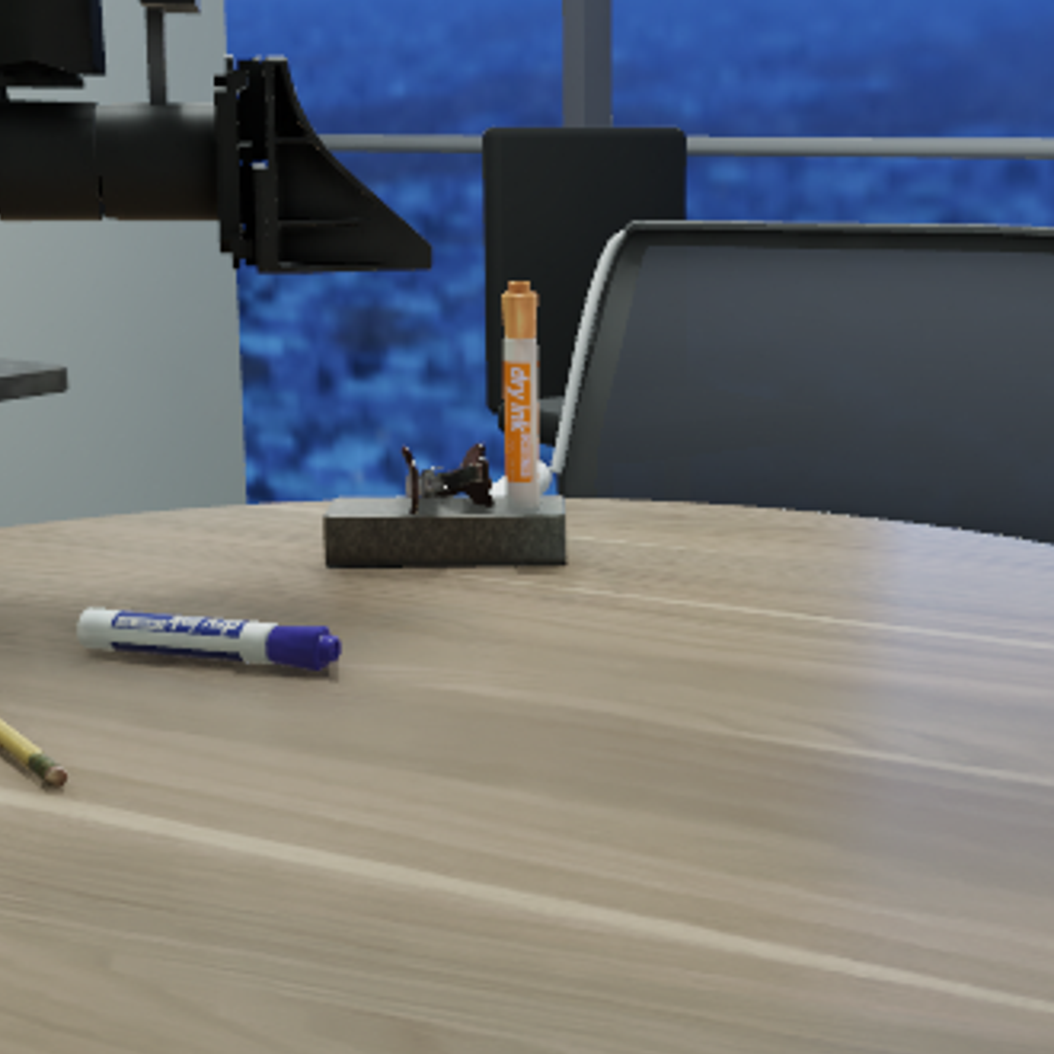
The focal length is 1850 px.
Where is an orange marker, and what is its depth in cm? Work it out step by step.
Position in the image: (525, 480)
Edge pixels: (522, 339), (522, 507)
Size in pixels = 507 - 339 = 168 px
Actual size: about 8.9 cm
Depth = focal length * actual size / size in pixels = 1850 * 8.9 / 168 = 98.0 cm
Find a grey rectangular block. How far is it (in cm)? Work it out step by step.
Position in the image: (384, 528)
Edge pixels: (322, 531), (564, 531)
Size in pixels = 564 - 322 = 242 px
Actual size: about 12.6 cm
Depth = focal length * actual size / size in pixels = 1850 * 12.6 / 242 = 96.3 cm
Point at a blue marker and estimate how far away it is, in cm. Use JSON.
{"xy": [231, 646], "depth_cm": 78.6}
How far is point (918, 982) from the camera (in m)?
0.499
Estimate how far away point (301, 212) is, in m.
0.889
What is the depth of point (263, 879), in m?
0.566
